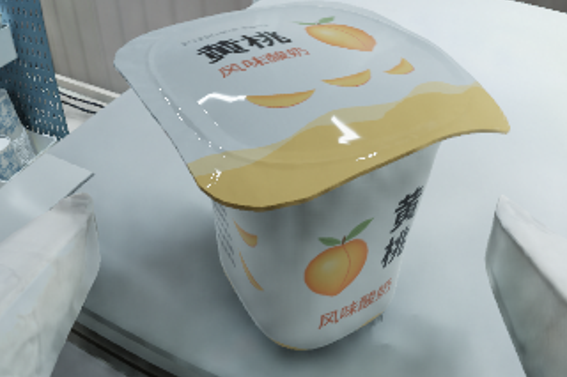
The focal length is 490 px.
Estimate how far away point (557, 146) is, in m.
0.175
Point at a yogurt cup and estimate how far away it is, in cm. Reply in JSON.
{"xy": [266, 131], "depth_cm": 7.4}
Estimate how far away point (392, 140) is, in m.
0.074
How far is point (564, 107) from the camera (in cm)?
19.9
